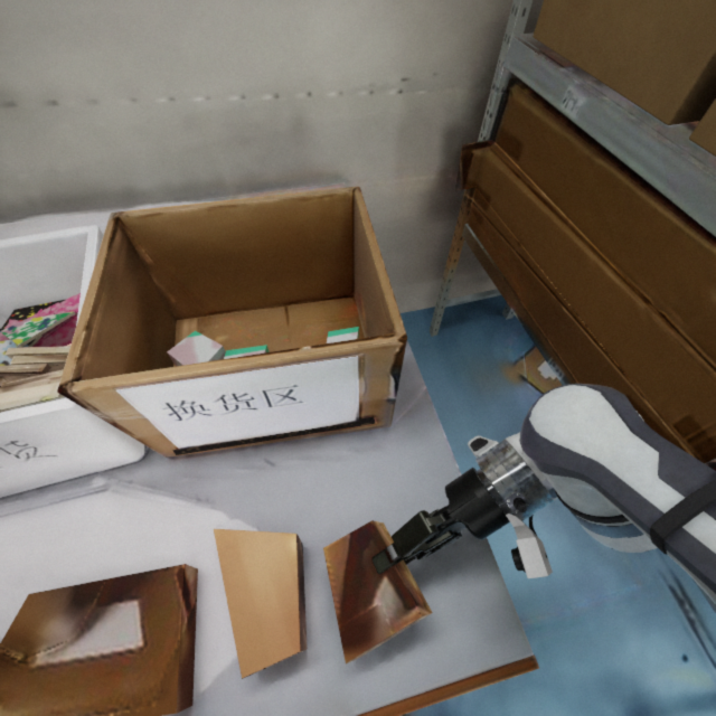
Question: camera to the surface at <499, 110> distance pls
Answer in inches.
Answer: 40.0 in.

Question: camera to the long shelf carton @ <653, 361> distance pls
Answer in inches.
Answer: 28.5 in.

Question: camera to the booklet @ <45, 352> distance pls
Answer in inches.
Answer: 23.4 in.

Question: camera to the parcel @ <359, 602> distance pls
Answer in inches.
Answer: 19.1 in.

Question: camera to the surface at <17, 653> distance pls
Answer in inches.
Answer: 19.0 in.

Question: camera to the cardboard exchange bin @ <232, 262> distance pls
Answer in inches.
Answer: 29.6 in.

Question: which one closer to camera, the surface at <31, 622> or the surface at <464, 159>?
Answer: The surface at <31, 622>.

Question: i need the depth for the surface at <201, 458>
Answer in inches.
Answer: 27.1 in.

